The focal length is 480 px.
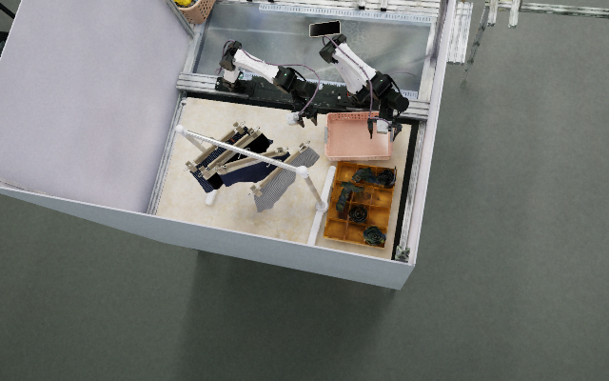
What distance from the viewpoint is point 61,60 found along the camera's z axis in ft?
5.313

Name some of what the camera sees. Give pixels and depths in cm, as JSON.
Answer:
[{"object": "white clothes rack", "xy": [324, 204], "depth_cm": 207.2}, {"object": "dark green cloth roll", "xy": [380, 236], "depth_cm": 196.7}, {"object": "phone", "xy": [324, 28], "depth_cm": 237.0}, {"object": "hanger", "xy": [261, 184], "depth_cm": 169.8}]

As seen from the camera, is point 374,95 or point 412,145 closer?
point 374,95

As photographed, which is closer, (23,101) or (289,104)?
(23,101)

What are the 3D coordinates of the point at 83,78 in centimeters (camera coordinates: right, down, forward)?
(-80.6, -40.7, 173.7)

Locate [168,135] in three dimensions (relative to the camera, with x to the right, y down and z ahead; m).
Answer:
(-0.677, -0.273, 2.378)

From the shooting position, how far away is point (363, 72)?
1812 millimetres

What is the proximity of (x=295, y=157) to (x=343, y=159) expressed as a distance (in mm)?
456

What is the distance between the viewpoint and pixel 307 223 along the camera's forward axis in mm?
2110

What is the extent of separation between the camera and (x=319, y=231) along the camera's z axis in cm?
209.3

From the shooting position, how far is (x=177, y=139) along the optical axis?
91.33 inches

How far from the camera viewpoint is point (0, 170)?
1450mm

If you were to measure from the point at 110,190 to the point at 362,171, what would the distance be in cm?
106.9

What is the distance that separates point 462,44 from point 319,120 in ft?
2.460

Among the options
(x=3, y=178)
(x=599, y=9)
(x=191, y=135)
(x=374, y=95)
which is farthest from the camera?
(x=599, y=9)

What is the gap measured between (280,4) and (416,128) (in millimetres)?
938

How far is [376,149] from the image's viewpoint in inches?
84.15

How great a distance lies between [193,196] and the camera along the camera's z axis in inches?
87.91
